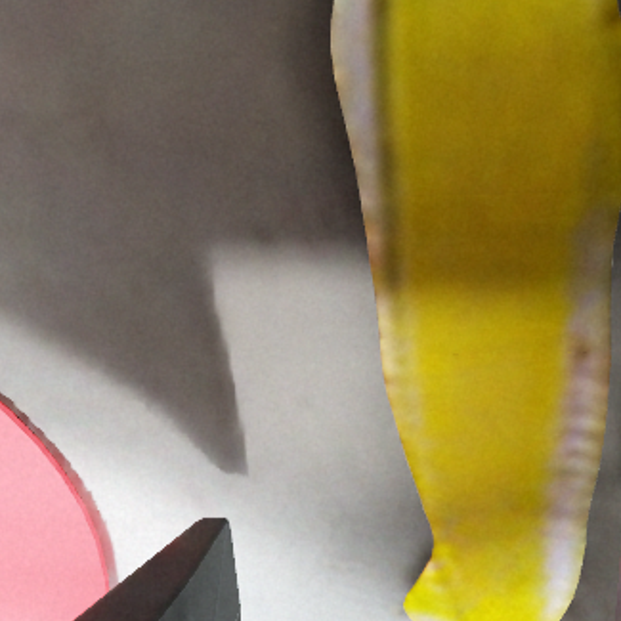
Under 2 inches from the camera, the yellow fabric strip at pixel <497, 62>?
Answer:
no
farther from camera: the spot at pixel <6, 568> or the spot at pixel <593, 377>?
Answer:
Looks like the spot at pixel <6, 568>.
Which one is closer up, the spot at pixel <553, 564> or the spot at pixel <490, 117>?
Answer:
The spot at pixel <490, 117> is closer.
